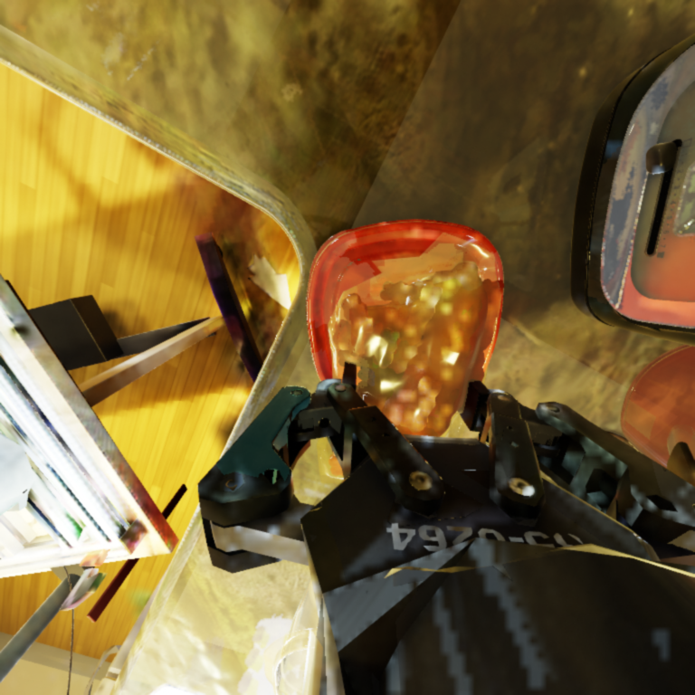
From where this photo was taken, how far away is point (417, 490)? (in mm)
66
From where this photo was taken, how far away is point (326, 423)? (in mm)
120
From where this photo was taken, how far away is point (357, 585)? (in mm)
46
From where this photo was taken, how far away is point (523, 503)? (in mm)
65
From where this photo was taken, how far away is point (71, 566)? (in mm)
531
From where this photo was taken, how far away is point (61, 593)? (in mm)
511
At what distance from the camera does point (275, 527) appear? (in mm)
69
Point (417, 490) and point (357, 585): distance? (in mm)
25
